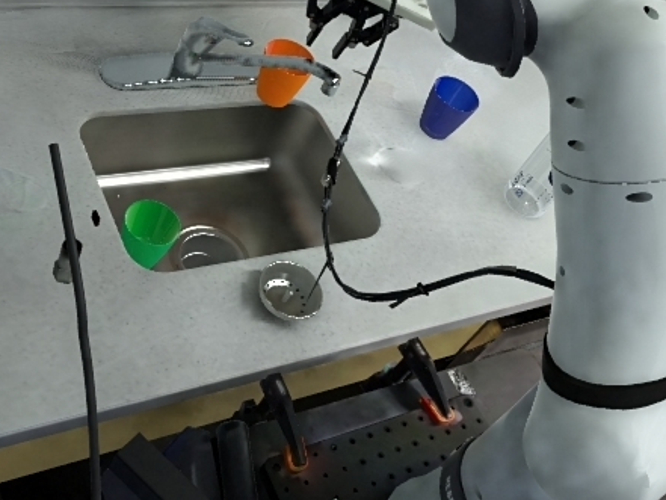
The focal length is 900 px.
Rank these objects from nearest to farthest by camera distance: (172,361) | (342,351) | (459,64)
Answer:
(172,361), (342,351), (459,64)

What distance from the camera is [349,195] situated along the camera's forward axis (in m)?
1.33

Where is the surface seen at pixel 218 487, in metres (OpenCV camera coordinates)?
(-0.119, 0.244, 0.932)

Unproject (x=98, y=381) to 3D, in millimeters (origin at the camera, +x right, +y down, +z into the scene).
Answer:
(-248, 139, 944)

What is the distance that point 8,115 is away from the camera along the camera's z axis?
1110 mm

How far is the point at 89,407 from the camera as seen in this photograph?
458 millimetres

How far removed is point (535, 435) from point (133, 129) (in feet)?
2.61

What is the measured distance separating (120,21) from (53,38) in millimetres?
115

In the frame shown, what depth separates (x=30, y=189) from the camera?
41.57 inches

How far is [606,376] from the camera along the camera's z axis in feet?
2.07

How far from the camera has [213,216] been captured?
135.4 cm

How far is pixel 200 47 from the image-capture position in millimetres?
1222

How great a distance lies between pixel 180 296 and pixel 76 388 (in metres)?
0.17

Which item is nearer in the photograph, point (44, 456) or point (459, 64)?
point (44, 456)

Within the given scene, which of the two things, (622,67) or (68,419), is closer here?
(622,67)

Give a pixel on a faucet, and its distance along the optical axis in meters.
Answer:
[194, 74], 1.266 meters

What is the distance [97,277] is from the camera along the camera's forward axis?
3.347 feet

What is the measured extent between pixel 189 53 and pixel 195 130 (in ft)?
0.42

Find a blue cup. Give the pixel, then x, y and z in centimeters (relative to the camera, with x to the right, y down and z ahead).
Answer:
[450, 98], at (18.7, -24.1, 143.0)

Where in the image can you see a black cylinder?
(243, 490)

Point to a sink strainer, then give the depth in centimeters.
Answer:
[280, 281], 112.1 centimeters
